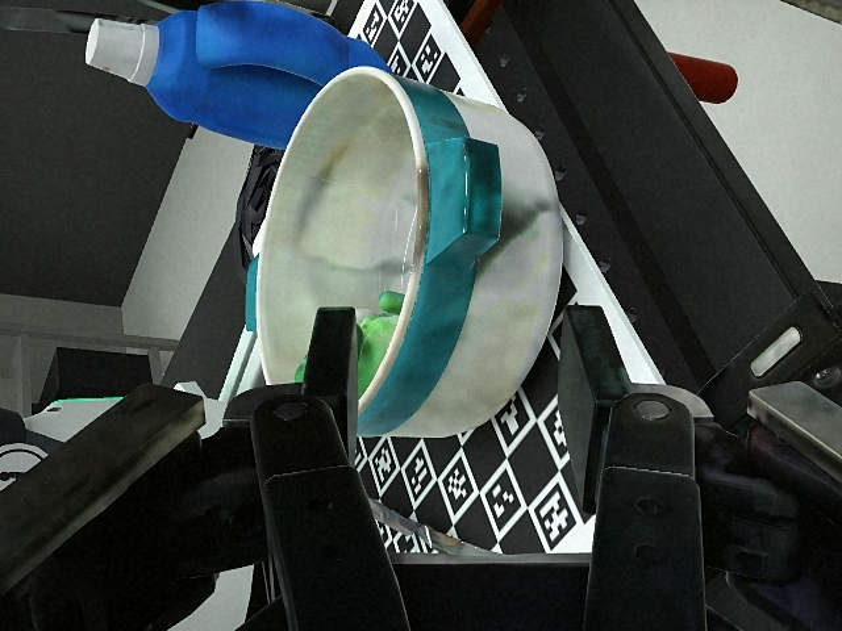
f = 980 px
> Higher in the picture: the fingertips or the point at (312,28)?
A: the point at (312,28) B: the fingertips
A
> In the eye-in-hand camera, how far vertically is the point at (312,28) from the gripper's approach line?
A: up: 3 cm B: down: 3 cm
A
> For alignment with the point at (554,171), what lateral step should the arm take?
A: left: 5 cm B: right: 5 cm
B
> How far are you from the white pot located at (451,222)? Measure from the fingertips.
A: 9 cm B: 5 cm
A
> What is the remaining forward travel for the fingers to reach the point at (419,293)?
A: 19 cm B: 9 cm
B
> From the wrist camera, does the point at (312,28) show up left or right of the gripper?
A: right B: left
B
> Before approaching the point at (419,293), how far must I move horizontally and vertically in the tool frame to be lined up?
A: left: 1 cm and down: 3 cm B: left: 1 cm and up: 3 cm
A
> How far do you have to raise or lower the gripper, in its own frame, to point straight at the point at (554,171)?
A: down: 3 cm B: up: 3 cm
A
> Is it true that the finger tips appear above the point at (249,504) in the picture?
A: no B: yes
B
